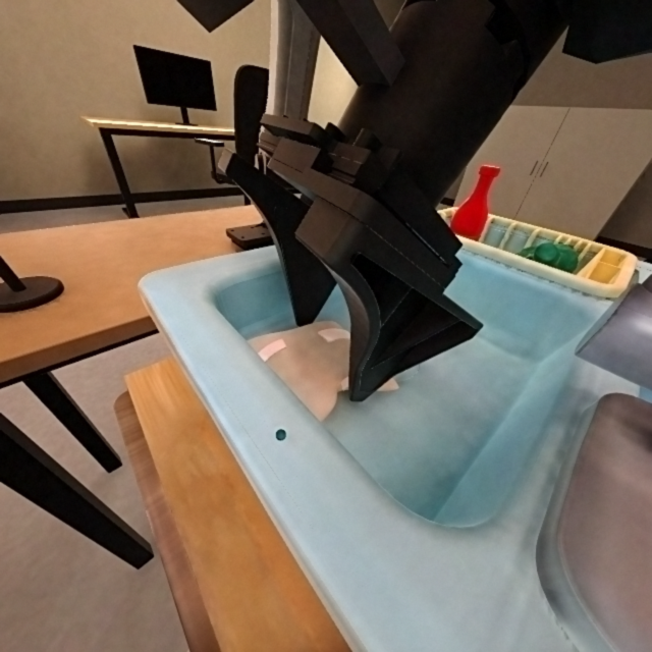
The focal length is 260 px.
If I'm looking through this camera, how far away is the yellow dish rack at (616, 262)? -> 9.9 inches, roughly.
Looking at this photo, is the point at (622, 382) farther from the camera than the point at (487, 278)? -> No
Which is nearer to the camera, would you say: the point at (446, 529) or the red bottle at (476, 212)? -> The point at (446, 529) is in front.
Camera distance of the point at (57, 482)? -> 14.6 inches from the camera.
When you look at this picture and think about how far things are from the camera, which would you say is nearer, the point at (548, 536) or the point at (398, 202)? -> The point at (548, 536) is closest.
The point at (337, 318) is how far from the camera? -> Looks like 9.1 inches.
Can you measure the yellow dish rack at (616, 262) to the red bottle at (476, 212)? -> Approximately 5.6 inches.
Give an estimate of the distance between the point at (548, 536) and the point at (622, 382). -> Approximately 3.9 inches.
